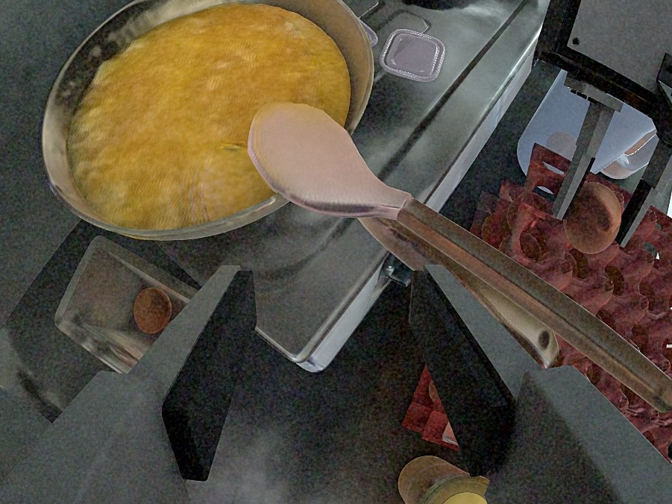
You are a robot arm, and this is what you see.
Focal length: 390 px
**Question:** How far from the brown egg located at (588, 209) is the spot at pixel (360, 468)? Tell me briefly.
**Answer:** About 13.2 inches, straight-line.

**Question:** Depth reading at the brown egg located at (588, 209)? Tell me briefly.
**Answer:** Around 8.1 inches.

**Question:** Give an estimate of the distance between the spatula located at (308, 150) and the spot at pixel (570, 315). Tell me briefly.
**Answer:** approx 7.0 inches

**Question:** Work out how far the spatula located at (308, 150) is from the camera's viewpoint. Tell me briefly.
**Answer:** Looks like 9.5 inches.

